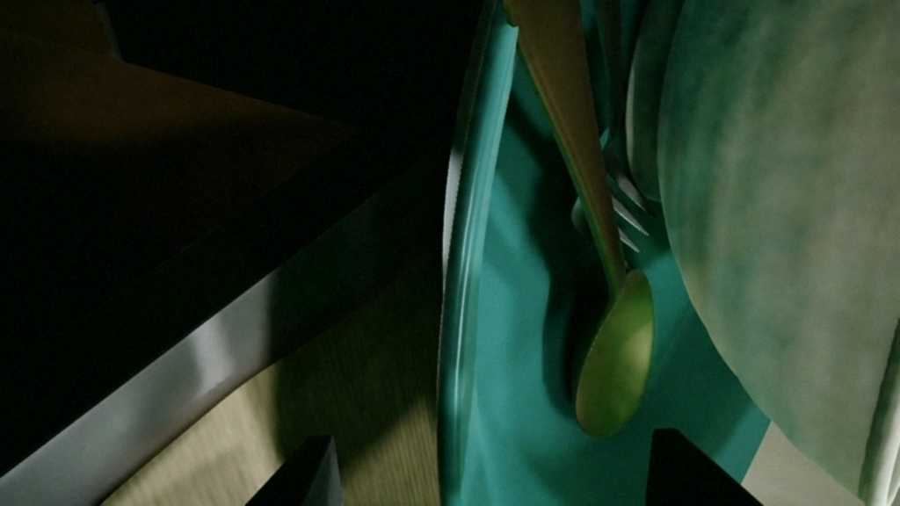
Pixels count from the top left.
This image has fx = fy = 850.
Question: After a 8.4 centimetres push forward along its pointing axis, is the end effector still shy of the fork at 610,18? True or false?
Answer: False

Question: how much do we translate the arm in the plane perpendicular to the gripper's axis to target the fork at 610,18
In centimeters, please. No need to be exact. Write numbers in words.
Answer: Two centimetres to the right, then five centimetres up

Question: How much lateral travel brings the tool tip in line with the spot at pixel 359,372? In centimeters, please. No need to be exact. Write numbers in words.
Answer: Two centimetres to the left

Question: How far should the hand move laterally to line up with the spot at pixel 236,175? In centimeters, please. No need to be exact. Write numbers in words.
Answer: Eleven centimetres to the left

